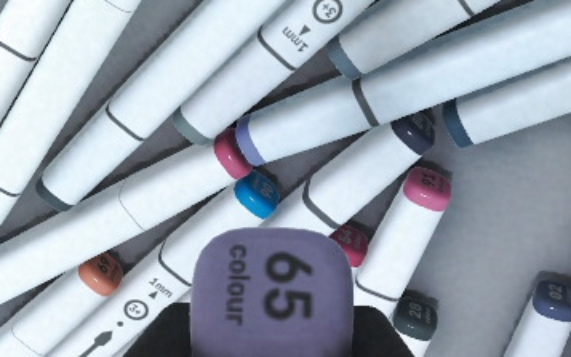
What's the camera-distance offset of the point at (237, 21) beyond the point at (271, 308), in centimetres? 22.9 cm
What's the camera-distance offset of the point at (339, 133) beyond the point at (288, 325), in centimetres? 24.4 cm
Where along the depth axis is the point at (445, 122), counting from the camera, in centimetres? 33.6 cm
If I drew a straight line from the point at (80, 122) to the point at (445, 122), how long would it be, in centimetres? 10.7 cm
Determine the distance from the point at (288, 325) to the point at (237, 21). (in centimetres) 23.6 cm
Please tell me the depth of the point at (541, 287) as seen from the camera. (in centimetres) 36.8 cm
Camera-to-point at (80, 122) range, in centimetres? 36.9 cm
